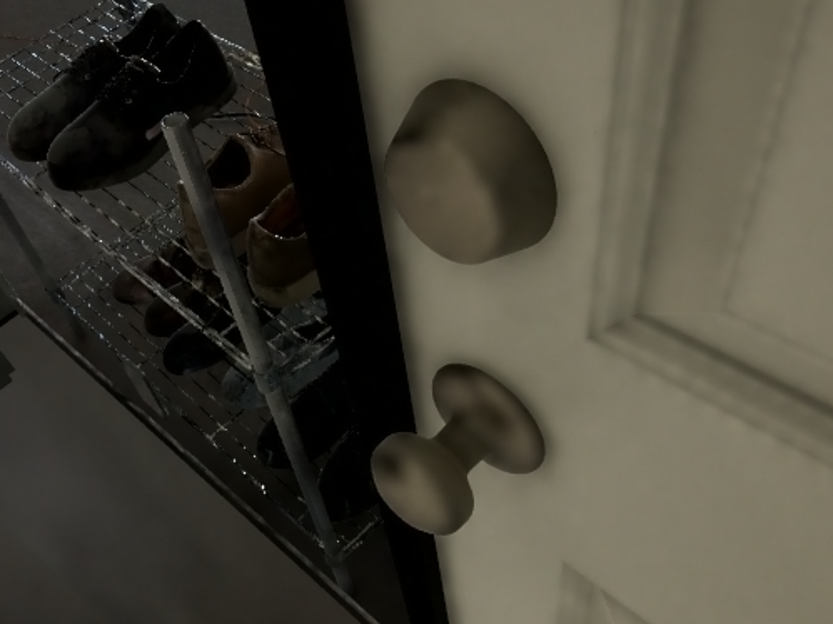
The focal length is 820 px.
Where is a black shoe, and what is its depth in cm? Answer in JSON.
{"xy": [181, 77], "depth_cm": 113.9}
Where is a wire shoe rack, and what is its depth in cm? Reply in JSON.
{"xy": [174, 127], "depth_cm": 64.4}
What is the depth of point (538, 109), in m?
0.235
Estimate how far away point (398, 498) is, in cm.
35.7
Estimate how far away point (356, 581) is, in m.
1.363
